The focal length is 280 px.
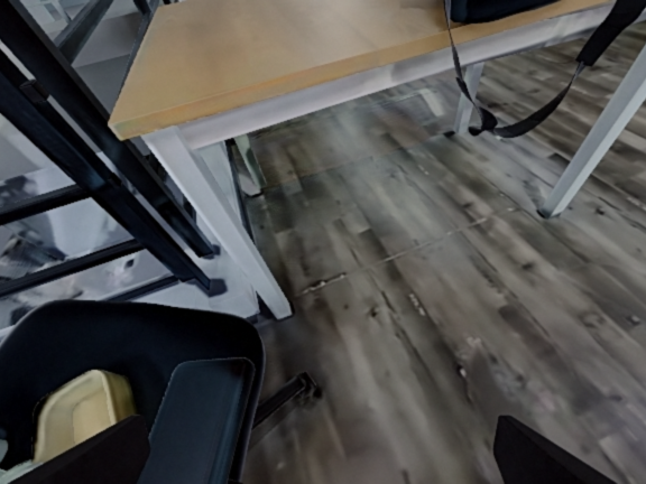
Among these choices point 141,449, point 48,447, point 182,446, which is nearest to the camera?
point 141,449

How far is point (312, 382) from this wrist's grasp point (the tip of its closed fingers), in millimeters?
808

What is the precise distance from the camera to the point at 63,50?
618 millimetres

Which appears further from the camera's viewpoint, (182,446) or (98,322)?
(98,322)

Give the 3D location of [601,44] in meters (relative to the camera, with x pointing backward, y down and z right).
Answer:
(-0.511, -0.386, 0.543)

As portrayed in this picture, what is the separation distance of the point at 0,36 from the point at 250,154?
83.3 cm

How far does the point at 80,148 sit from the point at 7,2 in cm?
23.2

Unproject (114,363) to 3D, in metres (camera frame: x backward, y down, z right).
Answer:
(-0.514, 0.217, -0.369)

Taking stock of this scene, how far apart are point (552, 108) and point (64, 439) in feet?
3.502

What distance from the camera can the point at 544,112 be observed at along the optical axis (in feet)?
1.937

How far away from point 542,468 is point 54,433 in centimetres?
62.3

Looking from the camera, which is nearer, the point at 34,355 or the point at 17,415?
the point at 17,415

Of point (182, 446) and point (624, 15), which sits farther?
point (624, 15)

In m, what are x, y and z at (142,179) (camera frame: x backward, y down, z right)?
(-0.764, -0.165, -0.477)

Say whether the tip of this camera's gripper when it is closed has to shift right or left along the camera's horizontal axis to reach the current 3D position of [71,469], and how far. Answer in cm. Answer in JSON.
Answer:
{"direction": "left", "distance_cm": 5.1}

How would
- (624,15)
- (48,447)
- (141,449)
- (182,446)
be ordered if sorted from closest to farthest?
(141,449)
(182,446)
(48,447)
(624,15)

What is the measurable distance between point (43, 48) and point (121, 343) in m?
0.556

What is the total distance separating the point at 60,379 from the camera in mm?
499

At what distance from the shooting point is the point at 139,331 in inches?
21.27

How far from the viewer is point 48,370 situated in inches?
19.88

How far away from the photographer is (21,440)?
0.465 metres

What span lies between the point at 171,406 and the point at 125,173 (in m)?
0.690

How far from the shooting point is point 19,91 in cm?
46.2

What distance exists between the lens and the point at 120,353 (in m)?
0.522

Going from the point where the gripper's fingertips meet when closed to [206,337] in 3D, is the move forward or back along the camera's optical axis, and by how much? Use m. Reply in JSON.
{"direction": "forward", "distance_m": 0.436}

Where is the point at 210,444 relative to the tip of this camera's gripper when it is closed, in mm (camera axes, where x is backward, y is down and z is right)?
(-154, 112, -92)

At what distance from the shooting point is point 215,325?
1.712ft
